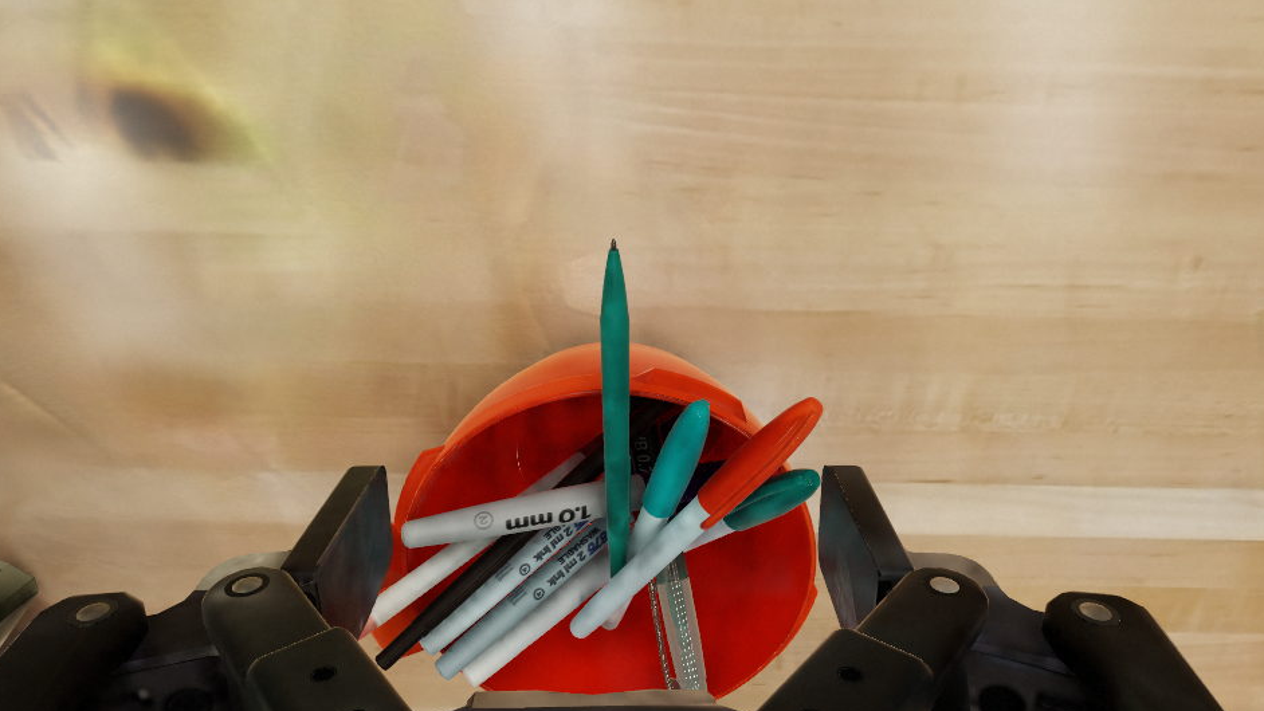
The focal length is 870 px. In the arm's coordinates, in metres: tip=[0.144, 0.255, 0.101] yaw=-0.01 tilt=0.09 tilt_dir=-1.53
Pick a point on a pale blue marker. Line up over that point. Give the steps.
Pale blue marker: pixel (569, 560)
Going straight down, the gripper lands at: (614, 352)
Error right in the image ~ -0.017 m
Error up in the image ~ -0.100 m
Image right, in the arm's axes = (cos(yaw), sin(yaw)) = (cos(-0.01), sin(-0.01)) = (1.000, -0.010)
Image up, in the arm's axes = (-sin(yaw), cos(yaw)) = (0.010, 1.000)
Move = error right * image right + error up * image up = -0.017 * (1.000, -0.010) + (-0.100) * (0.010, 1.000) = (-0.018, -0.100) m
Target = tip + move = (0.144, 0.255) + (-0.018, -0.100) = (0.126, 0.155) m
Distance to move = sqrt((-0.018)**2 + (-0.100)**2) = 0.102 m
Lined up to begin with (within 0.02 m)? 0.102 >= 0.02, so no
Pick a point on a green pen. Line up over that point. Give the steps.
Green pen: pixel (621, 515)
Going straight down, the gripper lands at: (614, 352)
Error right in the image ~ 0.002 m
Error up in the image ~ -0.069 m
Image right, in the arm's axes = (cos(yaw), sin(yaw)) = (cos(-0.01), sin(-0.01)) = (1.000, -0.010)
Image up, in the arm's axes = (-sin(yaw), cos(yaw)) = (0.010, 1.000)
Move = error right * image right + error up * image up = 0.002 * (1.000, -0.010) + (-0.069) * (0.010, 1.000) = (0.001, -0.069) m
Target = tip + move = (0.144, 0.255) + (0.001, -0.069) = (0.145, 0.186) m
Distance to move = sqrt(0.001**2 + (-0.069)**2) = 0.069 m
Lined up to begin with (within 0.02 m)? 0.069 >= 0.02, so no
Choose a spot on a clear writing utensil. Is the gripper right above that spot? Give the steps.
Clear writing utensil: pixel (678, 627)
Going straight down, the gripper lands at: (614, 352)
Error right in the image ~ 0.022 m
Error up in the image ~ -0.117 m
Image right, in the arm's axes = (cos(yaw), sin(yaw)) = (cos(-0.01), sin(-0.01)) = (1.000, -0.010)
Image up, in the arm's axes = (-sin(yaw), cos(yaw)) = (0.010, 1.000)
Move = error right * image right + error up * image up = 0.022 * (1.000, -0.010) + (-0.117) * (0.010, 1.000) = (0.021, -0.117) m
Target = tip + move = (0.144, 0.255) + (0.021, -0.117) = (0.165, 0.138) m
Distance to move = sqrt(0.021**2 + (-0.117)**2) = 0.119 m
Lined up (within 0.02 m)? 0.119 >= 0.02, so no
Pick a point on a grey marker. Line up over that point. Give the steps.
Grey marker: pixel (558, 513)
Going straight down, the gripper lands at: (614, 352)
Error right in the image ~ -0.019 m
Error up in the image ~ -0.069 m
Image right, in the arm's axes = (cos(yaw), sin(yaw)) = (cos(-0.01), sin(-0.01)) = (1.000, -0.010)
Image up, in the arm's axes = (-sin(yaw), cos(yaw)) = (0.010, 1.000)
Move = error right * image right + error up * image up = -0.019 * (1.000, -0.010) + (-0.069) * (0.010, 1.000) = (-0.020, -0.069) m
Target = tip + move = (0.144, 0.255) + (-0.020, -0.069) = (0.124, 0.186) m
Distance to move = sqrt((-0.020)**2 + (-0.069)**2) = 0.072 m
Lined up to begin with (within 0.02 m)? 0.072 >= 0.02, so no
